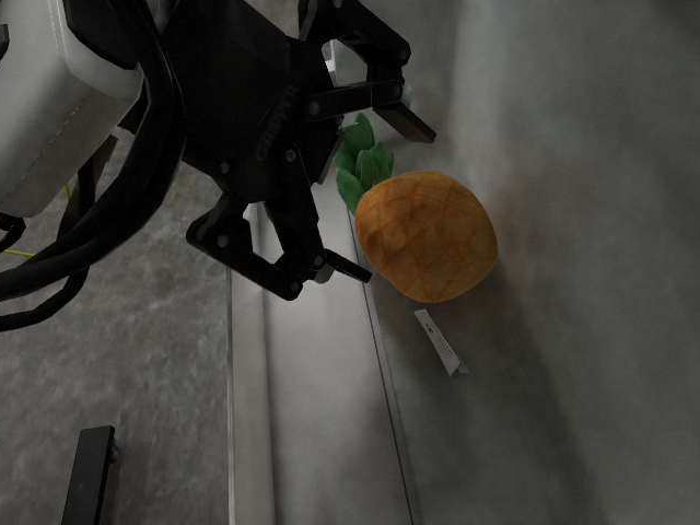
The z-distance from the camera to the pineapple plush toy at 438,222 is 306mm.
Straight-line distance, the spot at 331,354 to the pineapple plush toy at 438,222: 116mm.
The estimated distance from the spot at 634,508 to the spot at 515,465 is 74mm.
